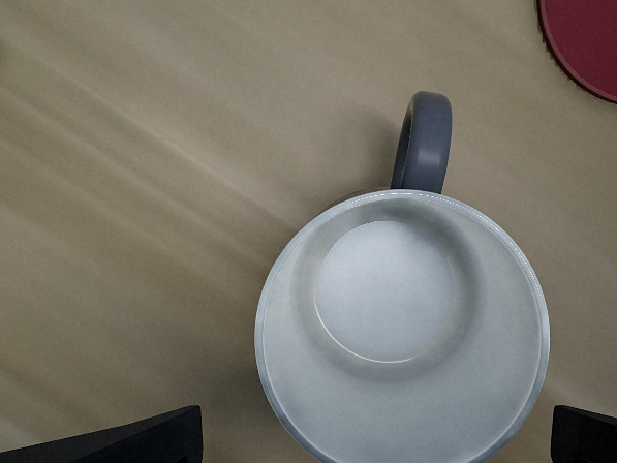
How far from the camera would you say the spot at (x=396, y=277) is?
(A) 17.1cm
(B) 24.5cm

B

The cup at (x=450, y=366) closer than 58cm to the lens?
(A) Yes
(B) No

A

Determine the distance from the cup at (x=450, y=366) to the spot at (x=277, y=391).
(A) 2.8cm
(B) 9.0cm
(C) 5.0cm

B

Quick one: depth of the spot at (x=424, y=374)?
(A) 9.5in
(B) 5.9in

A

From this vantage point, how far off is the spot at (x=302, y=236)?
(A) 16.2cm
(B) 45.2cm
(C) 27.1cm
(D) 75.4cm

A

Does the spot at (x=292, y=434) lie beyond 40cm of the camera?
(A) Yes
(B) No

B

